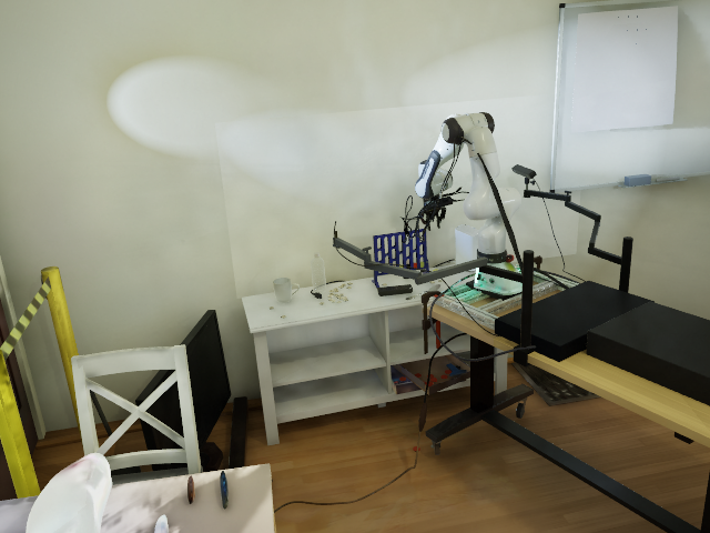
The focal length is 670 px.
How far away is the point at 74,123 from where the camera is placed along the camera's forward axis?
283.5 cm

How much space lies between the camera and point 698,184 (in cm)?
359.7

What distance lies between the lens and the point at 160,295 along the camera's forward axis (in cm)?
317.8

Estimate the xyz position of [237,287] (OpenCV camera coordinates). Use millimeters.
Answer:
(-568, 100, 3246)

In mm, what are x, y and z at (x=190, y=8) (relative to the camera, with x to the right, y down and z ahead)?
(-683, -1069, 2774)

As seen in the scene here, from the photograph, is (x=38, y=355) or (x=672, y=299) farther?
(x=672, y=299)

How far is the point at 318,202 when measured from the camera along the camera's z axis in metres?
3.184

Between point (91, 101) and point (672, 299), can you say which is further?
point (672, 299)

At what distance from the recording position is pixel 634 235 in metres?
3.623

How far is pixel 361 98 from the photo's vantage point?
3054mm

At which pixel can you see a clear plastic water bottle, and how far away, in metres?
(318, 282), 3.123 metres

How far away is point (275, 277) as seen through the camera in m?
3.269

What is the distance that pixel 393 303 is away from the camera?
299.9cm

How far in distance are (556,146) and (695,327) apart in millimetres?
1384

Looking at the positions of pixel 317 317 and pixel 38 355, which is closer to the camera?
pixel 317 317

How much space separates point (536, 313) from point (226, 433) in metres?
1.613

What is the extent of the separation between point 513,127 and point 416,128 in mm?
489

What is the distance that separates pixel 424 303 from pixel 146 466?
1.465 metres
